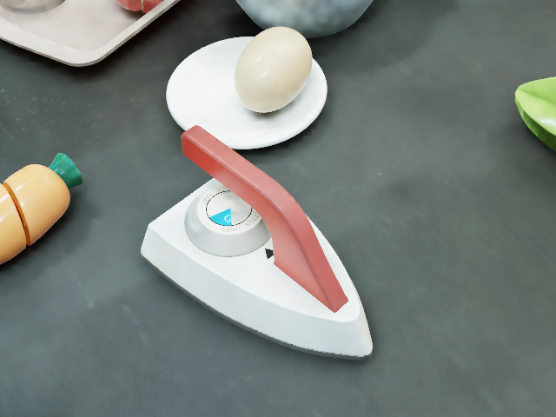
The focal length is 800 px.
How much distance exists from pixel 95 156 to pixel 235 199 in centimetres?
11.7

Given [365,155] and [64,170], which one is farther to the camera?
[365,155]

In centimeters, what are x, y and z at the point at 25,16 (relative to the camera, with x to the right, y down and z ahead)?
(-17.9, -13.6, 56.4)

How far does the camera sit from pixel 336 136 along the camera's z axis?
483mm

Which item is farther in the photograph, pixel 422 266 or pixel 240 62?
pixel 240 62

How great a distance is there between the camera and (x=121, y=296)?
1.355 feet

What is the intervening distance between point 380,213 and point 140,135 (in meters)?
0.16

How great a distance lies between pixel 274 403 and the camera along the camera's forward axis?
37.2 centimetres

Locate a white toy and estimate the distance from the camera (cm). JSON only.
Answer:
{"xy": [264, 263], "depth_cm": 39.1}

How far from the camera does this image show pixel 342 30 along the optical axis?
54.8 centimetres

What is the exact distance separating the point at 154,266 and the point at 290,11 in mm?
193

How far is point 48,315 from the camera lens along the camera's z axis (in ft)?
1.33

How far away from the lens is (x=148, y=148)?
48.1cm

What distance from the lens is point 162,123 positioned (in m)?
0.49

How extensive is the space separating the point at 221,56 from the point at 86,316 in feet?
0.66

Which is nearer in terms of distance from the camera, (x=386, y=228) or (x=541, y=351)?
(x=541, y=351)

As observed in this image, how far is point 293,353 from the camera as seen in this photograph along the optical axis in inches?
15.31

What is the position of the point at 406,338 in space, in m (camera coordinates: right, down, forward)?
(0.063, 0.064, 0.392)
